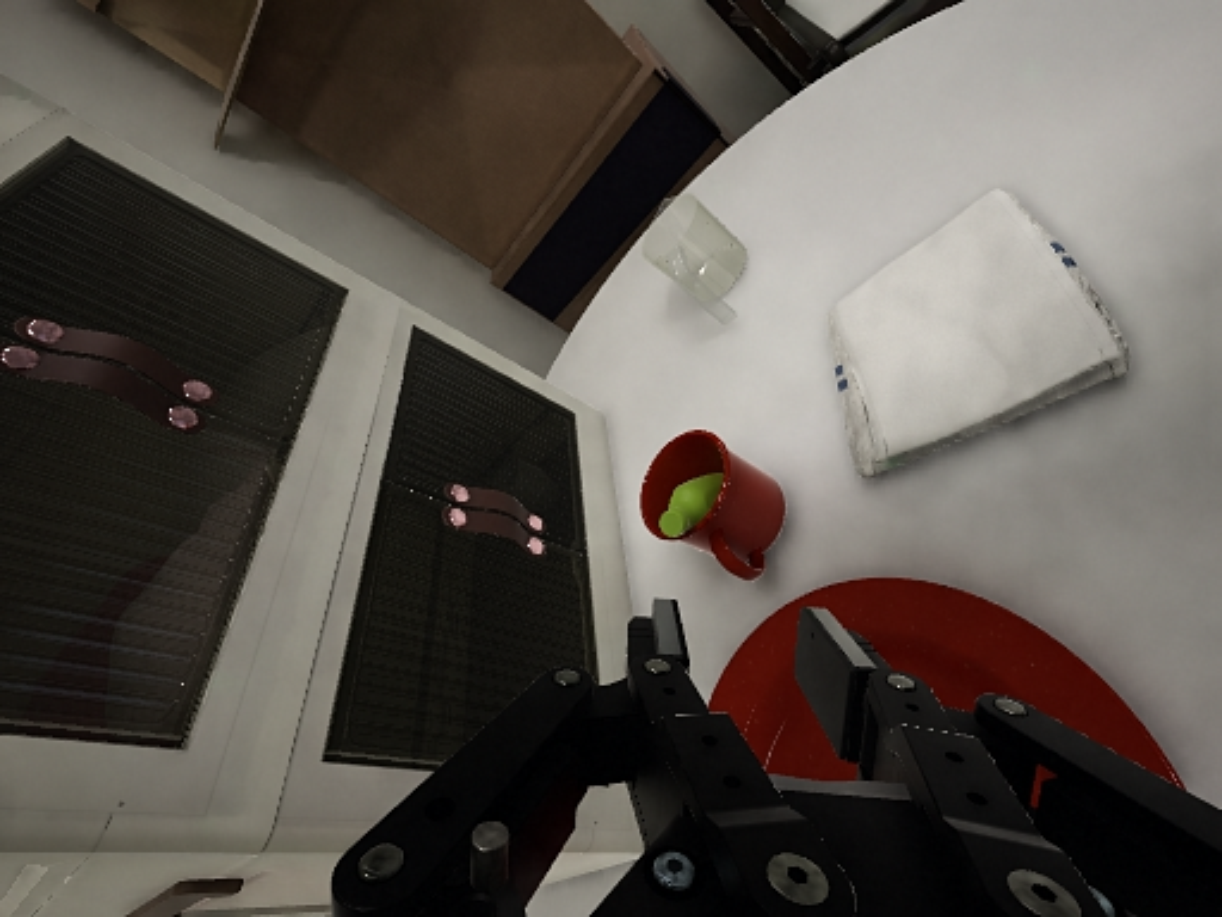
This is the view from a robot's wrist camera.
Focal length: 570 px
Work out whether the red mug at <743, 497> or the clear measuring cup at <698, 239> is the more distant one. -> The clear measuring cup
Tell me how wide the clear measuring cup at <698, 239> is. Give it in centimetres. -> 11.7 cm
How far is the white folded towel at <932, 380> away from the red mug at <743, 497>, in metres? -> 0.145 m
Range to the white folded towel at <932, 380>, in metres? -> 0.375 m
